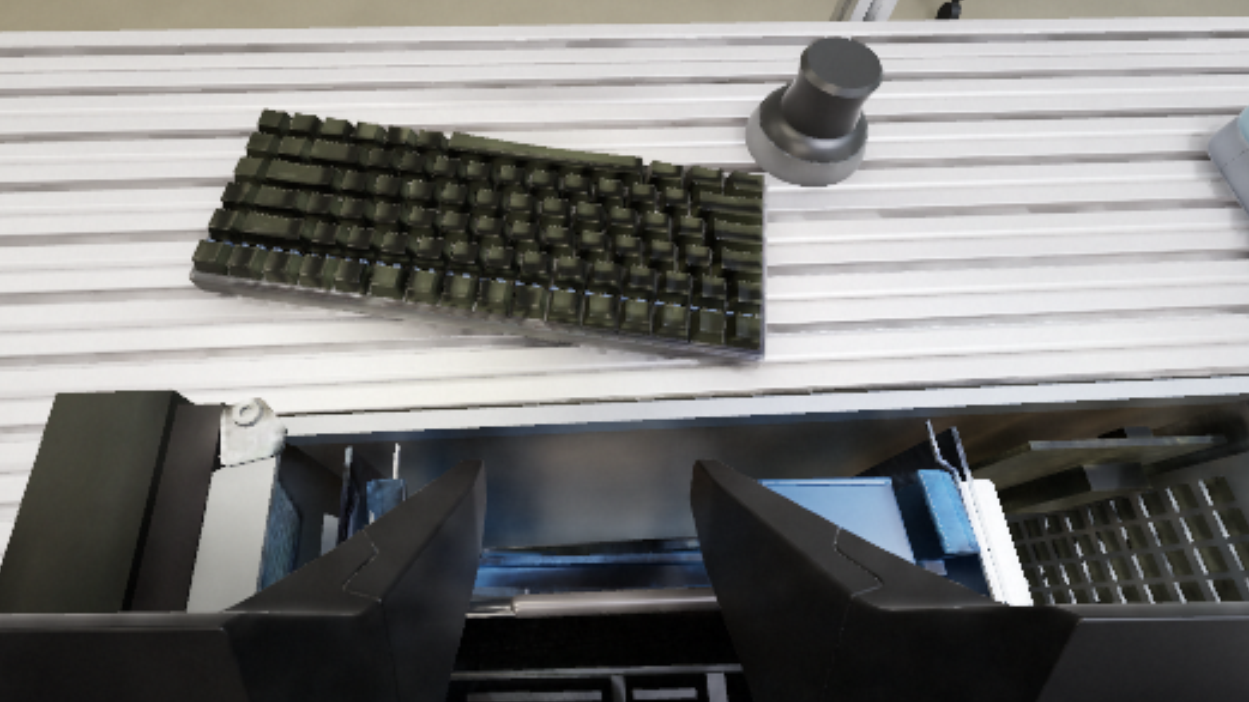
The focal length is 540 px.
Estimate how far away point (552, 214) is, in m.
0.300
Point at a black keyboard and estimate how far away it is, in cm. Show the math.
Location: (646, 264)
Edges: (223, 196), (766, 272)
Apparent size = √((766 - 223)² + (272 - 196)²) = 548 px
Actual size ≈ 30.1 cm
Depth = focal length × actual size / apparent size = 540 × 30.1 / 548 = 29.7 cm
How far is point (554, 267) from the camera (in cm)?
29.8
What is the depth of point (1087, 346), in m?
0.307
